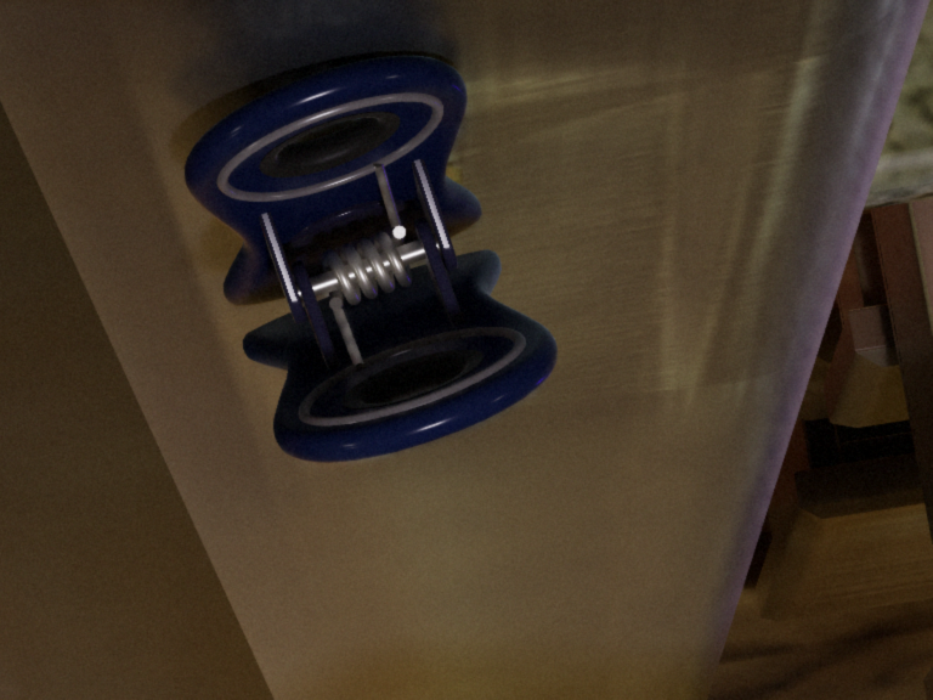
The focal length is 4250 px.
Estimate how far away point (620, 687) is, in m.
1.077
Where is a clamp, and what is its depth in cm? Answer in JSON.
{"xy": [461, 344], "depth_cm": 49.8}
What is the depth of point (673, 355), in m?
0.681
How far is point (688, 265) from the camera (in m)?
0.619
